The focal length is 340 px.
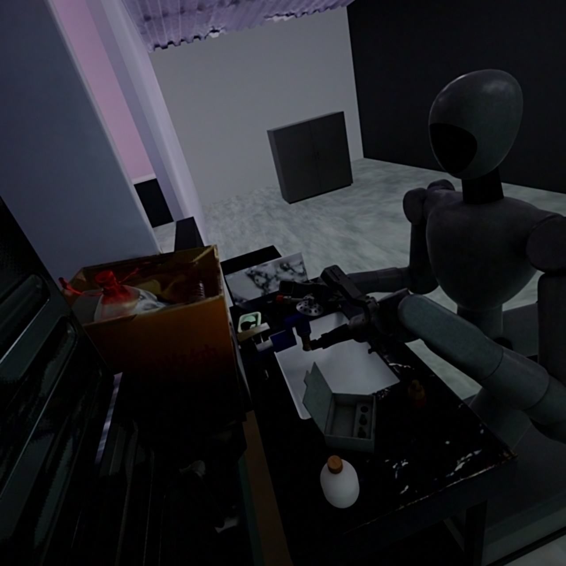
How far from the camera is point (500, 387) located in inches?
22.47

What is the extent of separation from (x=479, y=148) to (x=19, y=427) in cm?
87.9

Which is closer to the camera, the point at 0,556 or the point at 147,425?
the point at 0,556

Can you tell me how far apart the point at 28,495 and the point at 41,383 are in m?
0.15

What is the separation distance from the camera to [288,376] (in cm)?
123.7

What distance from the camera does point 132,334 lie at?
0.96 meters

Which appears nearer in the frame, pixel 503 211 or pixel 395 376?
pixel 503 211

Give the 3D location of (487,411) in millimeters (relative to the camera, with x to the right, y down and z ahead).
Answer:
(697, 437, 1152)

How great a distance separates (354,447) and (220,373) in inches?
19.92

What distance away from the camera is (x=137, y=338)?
972mm

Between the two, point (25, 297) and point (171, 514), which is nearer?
point (25, 297)

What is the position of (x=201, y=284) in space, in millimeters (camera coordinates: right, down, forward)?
(-293, 6, 1218)

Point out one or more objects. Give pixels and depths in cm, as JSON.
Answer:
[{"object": "tap", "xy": [250, 350], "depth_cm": 99.2}, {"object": "blue attachment", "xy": [279, 345], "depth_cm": 102.3}, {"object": "grey disc", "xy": [316, 308], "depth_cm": 89.8}, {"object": "case", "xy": [336, 421], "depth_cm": 85.9}, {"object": "white bottle", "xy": [343, 486], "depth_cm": 65.6}]

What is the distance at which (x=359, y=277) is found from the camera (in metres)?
1.16

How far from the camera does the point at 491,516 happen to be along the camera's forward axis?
1.09 meters

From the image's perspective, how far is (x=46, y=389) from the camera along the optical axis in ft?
1.60

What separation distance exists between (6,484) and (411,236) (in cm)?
108.2

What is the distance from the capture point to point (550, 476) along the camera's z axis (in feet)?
3.78
